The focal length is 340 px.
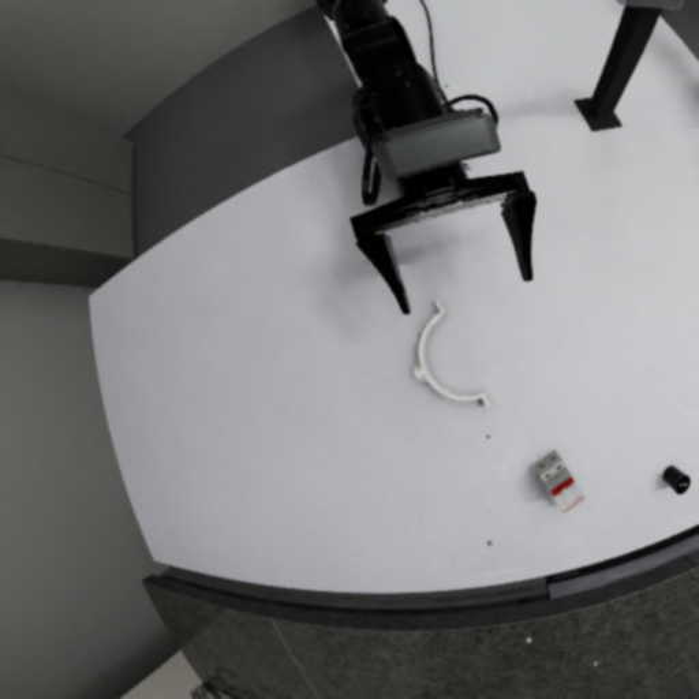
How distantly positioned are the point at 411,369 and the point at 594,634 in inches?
19.29

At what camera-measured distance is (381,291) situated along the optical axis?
1.520 feet

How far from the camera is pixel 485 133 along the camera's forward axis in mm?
168

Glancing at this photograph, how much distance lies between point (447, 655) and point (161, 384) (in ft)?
2.305

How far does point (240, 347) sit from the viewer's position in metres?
0.547

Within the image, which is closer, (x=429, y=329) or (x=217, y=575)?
(x=429, y=329)

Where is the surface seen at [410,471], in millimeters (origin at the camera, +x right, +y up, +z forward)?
(85, -172, 458)

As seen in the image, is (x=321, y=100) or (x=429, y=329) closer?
(x=429, y=329)

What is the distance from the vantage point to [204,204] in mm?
1497

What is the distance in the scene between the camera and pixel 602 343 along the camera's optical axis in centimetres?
36.2

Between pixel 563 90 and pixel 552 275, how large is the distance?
0.308 metres

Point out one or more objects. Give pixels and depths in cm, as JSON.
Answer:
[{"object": "black cylinder", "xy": [679, 483], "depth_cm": 28.4}, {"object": "white pipe clamp", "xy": [425, 376], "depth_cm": 42.7}, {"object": "circuit breaker", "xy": [545, 466], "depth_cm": 37.0}]

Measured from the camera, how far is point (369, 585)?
0.487 meters

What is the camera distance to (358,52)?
216mm

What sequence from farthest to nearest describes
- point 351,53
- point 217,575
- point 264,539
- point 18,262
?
1. point 18,262
2. point 217,575
3. point 264,539
4. point 351,53

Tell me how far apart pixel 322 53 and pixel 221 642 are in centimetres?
220.9

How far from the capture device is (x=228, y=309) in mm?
554

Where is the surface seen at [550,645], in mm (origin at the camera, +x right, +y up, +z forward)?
(284, -418, 298)
